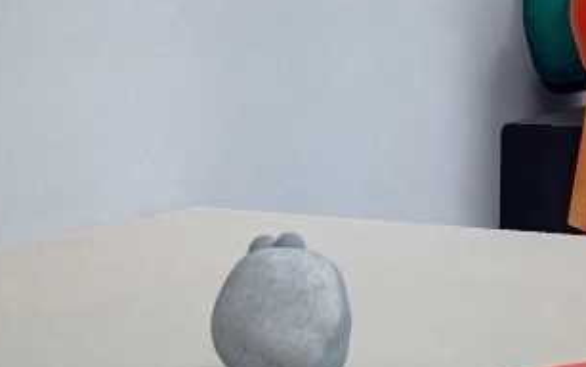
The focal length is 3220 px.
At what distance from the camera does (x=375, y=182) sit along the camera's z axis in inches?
115.54

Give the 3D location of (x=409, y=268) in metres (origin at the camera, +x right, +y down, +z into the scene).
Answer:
(0.082, 0.060, 2.263)

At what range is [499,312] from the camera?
206.7 centimetres

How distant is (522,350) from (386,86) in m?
1.042

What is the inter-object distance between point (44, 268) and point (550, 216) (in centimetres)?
99.8

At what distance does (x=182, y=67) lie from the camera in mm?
2609

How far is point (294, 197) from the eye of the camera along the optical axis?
2797 millimetres

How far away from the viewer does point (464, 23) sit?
3.086 m

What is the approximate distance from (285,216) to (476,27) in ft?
2.031

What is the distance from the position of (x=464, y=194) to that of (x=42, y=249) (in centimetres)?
84.0

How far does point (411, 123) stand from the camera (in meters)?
2.995

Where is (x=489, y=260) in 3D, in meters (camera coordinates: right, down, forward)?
(0.141, 0.055, 2.305)

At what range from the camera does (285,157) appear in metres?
2.777

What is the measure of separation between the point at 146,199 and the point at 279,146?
0.744 feet

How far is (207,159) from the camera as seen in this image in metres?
2.655

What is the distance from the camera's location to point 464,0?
10.114ft

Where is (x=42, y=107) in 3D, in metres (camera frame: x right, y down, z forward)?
(-0.188, -0.057, 2.426)
